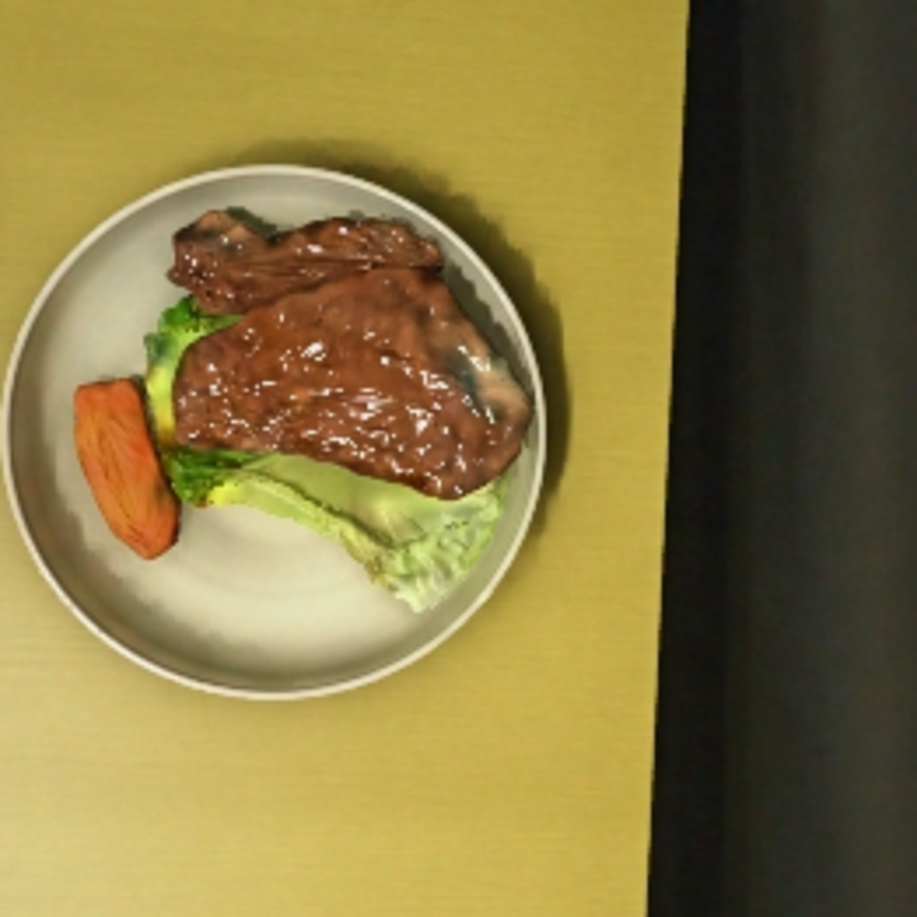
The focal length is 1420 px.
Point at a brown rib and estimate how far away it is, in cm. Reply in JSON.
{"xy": [257, 260], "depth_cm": 56.2}
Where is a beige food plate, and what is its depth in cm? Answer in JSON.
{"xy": [271, 624], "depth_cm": 57.7}
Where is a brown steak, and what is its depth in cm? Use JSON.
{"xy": [372, 355], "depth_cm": 55.5}
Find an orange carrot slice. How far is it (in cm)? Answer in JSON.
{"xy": [127, 502], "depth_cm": 56.1}
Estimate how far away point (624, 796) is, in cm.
60.3
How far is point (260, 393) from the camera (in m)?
0.556
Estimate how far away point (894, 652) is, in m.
0.510
